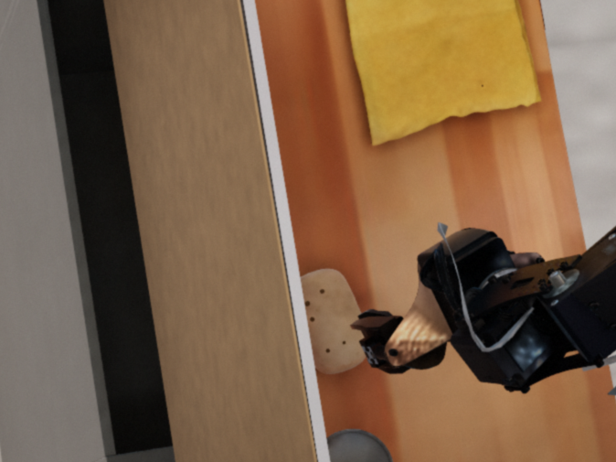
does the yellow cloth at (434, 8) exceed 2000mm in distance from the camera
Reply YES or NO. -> NO
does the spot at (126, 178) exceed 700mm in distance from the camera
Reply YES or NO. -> YES
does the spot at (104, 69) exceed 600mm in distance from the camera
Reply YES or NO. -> YES
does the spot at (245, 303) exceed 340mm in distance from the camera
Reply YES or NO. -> YES
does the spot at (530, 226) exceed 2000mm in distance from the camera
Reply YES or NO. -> NO
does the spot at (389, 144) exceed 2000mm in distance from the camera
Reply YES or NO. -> NO
